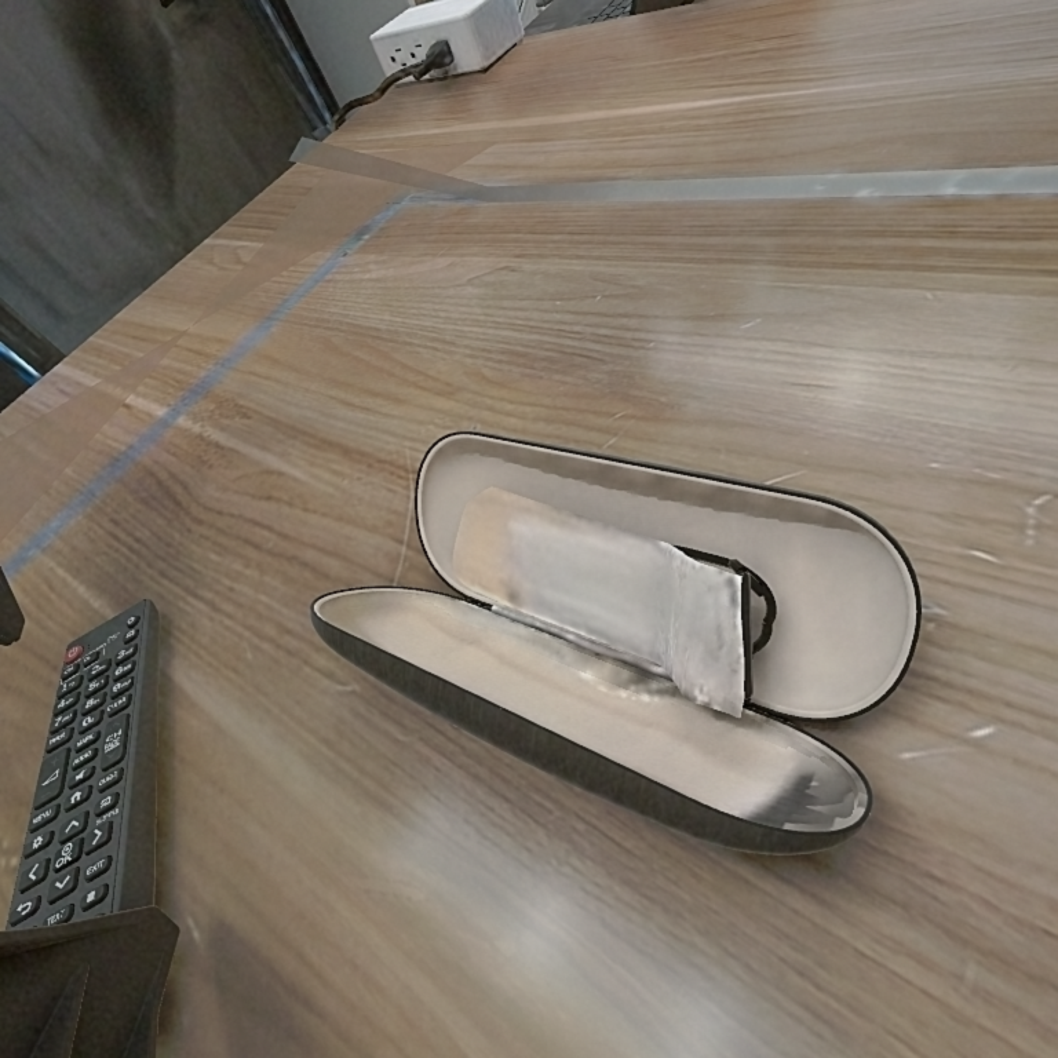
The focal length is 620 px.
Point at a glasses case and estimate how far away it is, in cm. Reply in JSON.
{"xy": [667, 762], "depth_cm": 16.0}
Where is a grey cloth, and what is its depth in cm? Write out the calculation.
Pixel: (591, 598)
Edges: (591, 637), (637, 534)
Size in the image = sqrt((637 - 591)**2 + (637 - 534)**2) = 113 px
Actual size ~ 3.7 cm
Depth = focal length * actual size / size in the image = 620 * 3.7 / 113 = 20.3 cm
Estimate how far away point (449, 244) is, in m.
0.412
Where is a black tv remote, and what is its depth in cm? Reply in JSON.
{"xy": [84, 835], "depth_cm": 20.9}
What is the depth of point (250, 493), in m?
0.325
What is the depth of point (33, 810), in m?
0.225
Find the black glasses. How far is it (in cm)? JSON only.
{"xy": [747, 637], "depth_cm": 16.2}
